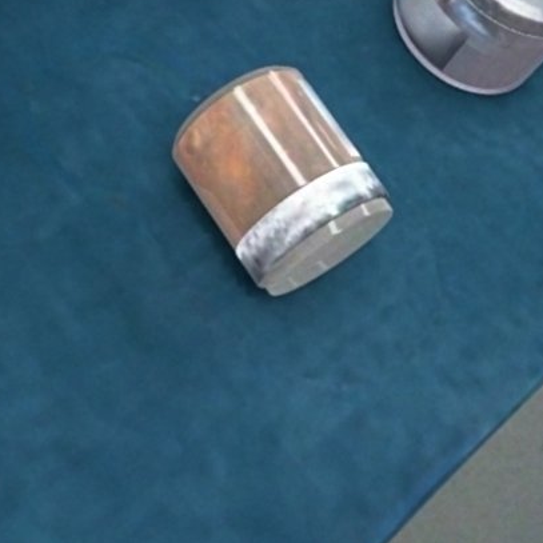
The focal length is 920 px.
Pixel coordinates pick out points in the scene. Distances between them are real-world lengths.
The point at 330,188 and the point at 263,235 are 0.03m apart.
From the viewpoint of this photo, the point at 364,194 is 0.38m away.
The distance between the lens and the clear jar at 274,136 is 0.38m.
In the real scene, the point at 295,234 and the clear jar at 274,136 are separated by 0.04m, point to point.
